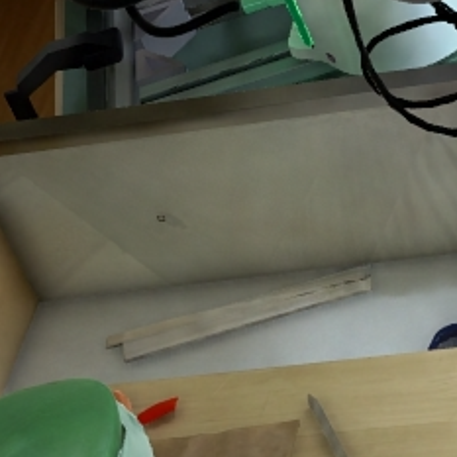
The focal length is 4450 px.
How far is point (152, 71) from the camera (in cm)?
335.9
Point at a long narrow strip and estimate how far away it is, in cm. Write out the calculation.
Pixel: (328, 283)
Endpoints: (106, 343), (370, 270)
Size in the image = sqrt((370 - 106)**2 + (343 - 270)**2) = 274 px
Physical size ~ 20.3 cm
Distance from the camera = focal length * physical size / size in the image = 4450 * 20.3 / 274 = 329.7 cm
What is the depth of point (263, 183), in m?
3.180
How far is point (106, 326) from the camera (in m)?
3.257
